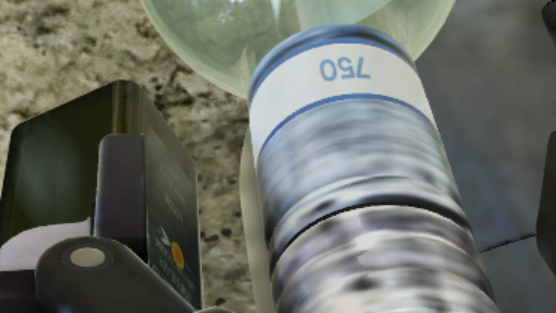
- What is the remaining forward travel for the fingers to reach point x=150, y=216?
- 22.3 cm in the pointing direction.
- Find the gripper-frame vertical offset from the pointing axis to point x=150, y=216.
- Go 12.8 cm down.
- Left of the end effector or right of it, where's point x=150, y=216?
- My answer: left.
